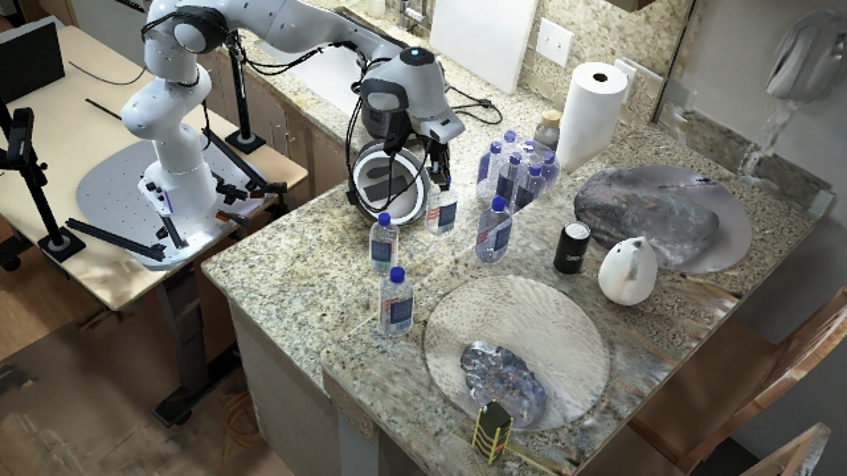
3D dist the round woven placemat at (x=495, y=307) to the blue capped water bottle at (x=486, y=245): 0.14 meters
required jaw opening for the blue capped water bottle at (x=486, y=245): 0.07 meters
